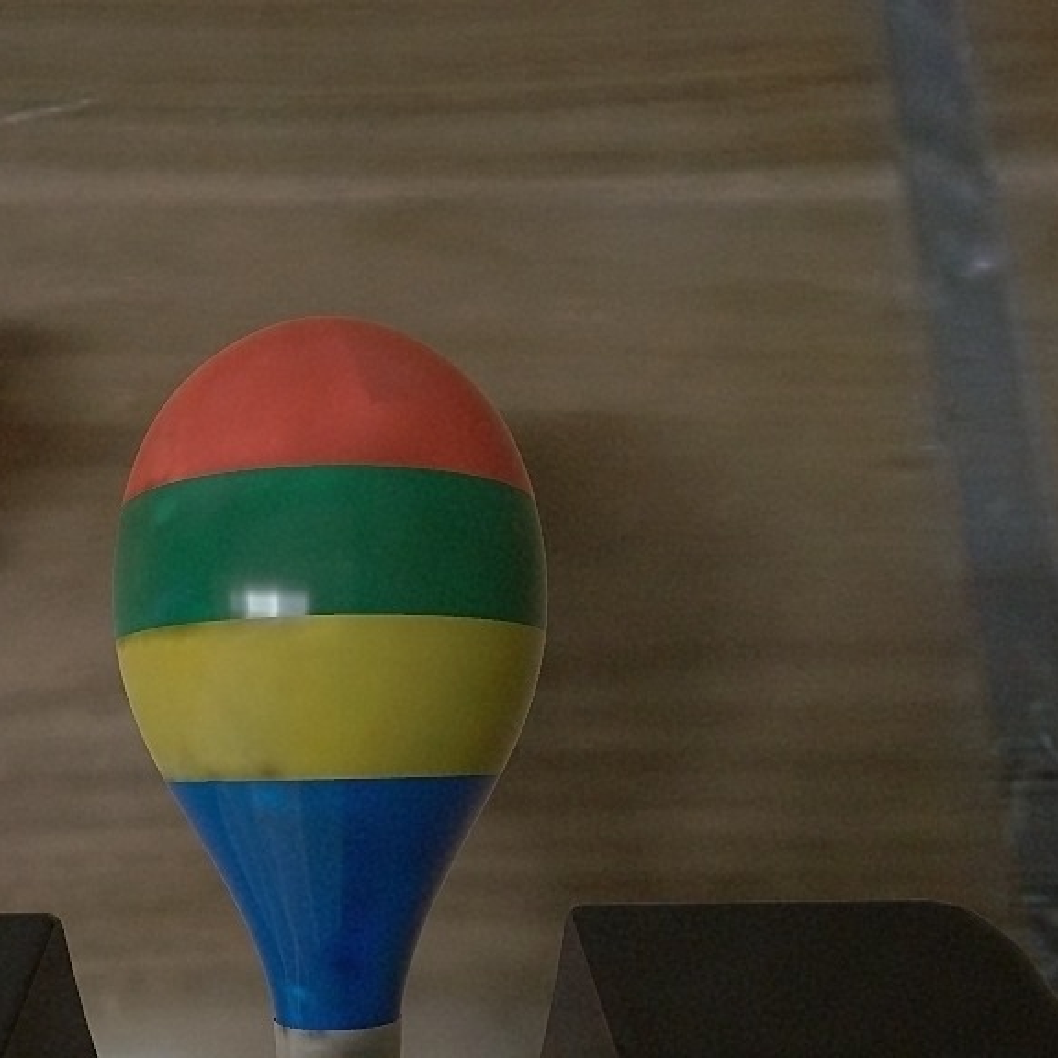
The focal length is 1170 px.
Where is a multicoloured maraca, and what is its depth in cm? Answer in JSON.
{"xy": [283, 539], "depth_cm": 12.8}
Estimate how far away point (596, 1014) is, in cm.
4.9
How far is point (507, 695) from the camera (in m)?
0.138
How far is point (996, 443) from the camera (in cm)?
23.2
